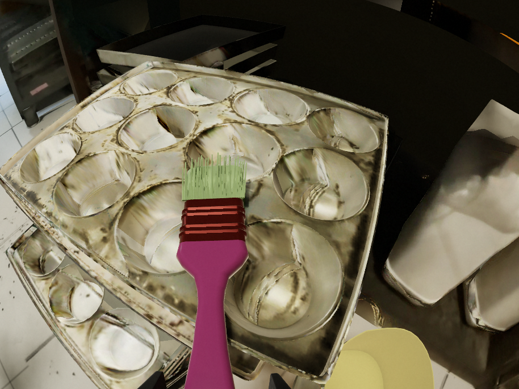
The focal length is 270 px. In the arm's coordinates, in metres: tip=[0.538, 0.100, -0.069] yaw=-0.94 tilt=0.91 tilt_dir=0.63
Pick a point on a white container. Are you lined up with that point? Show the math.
White container: at (431, 247)
Spot straight below the gripper: (217, 383)
Gap right in the image ~ 0.280 m
Gap up in the image ~ 0.135 m
Image right, in the arm's axes = (cos(yaw), sin(yaw)) = (cos(-0.94), sin(-0.94)) = (0.590, -0.808)
Image up, in the arm's axes = (-sin(yaw), cos(yaw)) = (0.808, 0.590)
Move = gap right * image right + gap up * image up = 0.280 * (0.590, -0.808) + 0.135 * (0.808, 0.590) = (0.274, -0.147) m
New position = tip + move = (0.538, 0.100) + (0.274, -0.147) = (0.812, -0.047) m
Length of the move = sqrt(0.274**2 + (-0.147)**2) = 0.311 m
Lined up (within 0.02 m)? 0.311 >= 0.02, so no
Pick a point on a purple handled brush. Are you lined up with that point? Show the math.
Purple handled brush: at (200, 244)
Spot straight below the gripper: (217, 383)
Gap right in the image ~ -0.010 m
Gap up in the image ~ 0.071 m
Image right, in the arm's axes = (cos(yaw), sin(yaw)) = (cos(-0.94), sin(-0.94)) = (0.590, -0.808)
Image up, in the arm's axes = (-sin(yaw), cos(yaw)) = (0.808, 0.590)
Move = gap right * image right + gap up * image up = -0.010 * (0.590, -0.808) + 0.071 * (0.808, 0.590) = (0.051, 0.050) m
New position = tip + move = (0.538, 0.100) + (0.051, 0.050) = (0.589, 0.150) m
Length of the move = sqrt(0.051**2 + 0.050**2) = 0.071 m
Lined up (within 0.02 m)? 0.071 >= 0.02, so no
